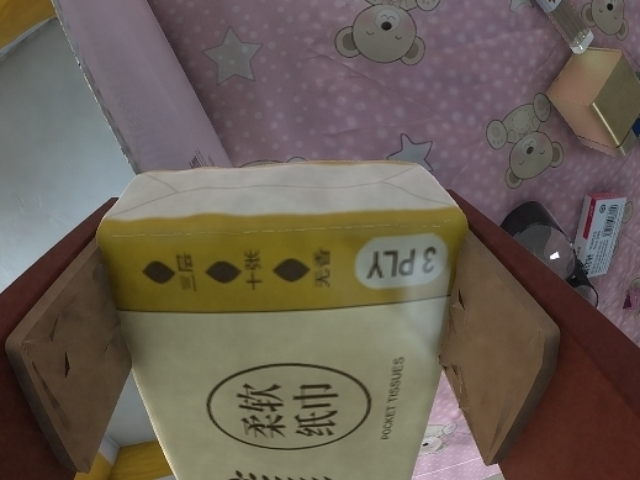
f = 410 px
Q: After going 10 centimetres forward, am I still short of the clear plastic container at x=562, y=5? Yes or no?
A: yes
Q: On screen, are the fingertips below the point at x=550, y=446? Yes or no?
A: No.
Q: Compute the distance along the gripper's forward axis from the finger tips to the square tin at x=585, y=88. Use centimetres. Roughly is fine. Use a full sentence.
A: Along the tool axis, the square tin at x=585, y=88 sits beyond the tool tip by 14 centimetres.
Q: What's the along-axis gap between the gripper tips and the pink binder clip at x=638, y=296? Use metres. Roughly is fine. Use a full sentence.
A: Looking down the gripper's axis, the fingertips are behind the pink binder clip at x=638, y=296 by 0.17 metres.
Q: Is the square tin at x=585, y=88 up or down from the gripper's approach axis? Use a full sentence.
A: For pointing at the square tin at x=585, y=88, the required vertical shift in the gripper's frame is up.
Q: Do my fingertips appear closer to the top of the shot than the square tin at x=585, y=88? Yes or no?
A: No.
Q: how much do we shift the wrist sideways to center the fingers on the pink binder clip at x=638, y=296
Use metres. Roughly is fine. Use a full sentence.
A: Seen from the wrist camera, the pink binder clip at x=638, y=296 is offset from the fingertips by 0.35 metres right.
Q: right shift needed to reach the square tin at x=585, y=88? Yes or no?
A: yes
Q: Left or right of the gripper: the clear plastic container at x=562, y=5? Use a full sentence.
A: With respect to the fingers, the clear plastic container at x=562, y=5 is located on the right.
